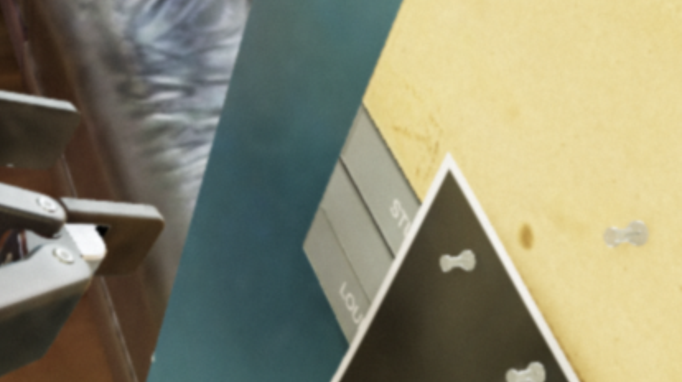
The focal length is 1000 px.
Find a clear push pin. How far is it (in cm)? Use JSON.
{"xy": [633, 232], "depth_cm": 34.9}
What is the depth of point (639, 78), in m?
0.35
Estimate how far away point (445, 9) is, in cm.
44.5
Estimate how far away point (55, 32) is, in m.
1.86
